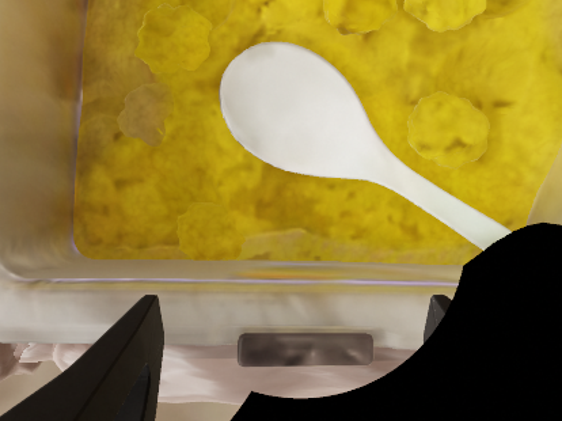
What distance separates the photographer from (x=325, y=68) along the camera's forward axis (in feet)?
1.065

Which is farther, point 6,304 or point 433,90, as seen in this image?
point 433,90

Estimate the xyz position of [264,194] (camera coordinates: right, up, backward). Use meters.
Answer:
(-0.010, 0.009, -0.339)

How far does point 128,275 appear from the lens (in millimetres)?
271

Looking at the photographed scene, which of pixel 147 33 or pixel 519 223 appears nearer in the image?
pixel 147 33

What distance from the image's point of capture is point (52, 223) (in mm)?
317

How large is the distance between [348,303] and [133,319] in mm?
147

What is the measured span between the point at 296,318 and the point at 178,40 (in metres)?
0.172

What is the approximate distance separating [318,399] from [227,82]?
311 millimetres

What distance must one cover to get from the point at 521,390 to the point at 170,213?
35.7 cm

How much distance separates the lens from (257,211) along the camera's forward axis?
0.340 metres

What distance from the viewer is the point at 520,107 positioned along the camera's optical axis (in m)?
0.314

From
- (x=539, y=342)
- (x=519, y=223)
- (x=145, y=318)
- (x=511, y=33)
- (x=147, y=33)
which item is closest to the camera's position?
(x=539, y=342)

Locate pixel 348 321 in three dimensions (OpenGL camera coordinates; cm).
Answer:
(2.9, -4.8, -25.0)

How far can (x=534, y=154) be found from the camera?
0.320 metres

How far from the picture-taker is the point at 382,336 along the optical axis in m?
0.257

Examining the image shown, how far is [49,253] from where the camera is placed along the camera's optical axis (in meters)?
0.309

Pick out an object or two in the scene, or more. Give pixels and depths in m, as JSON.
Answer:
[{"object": "white plastic spoon", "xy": [330, 122], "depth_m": 0.331}]
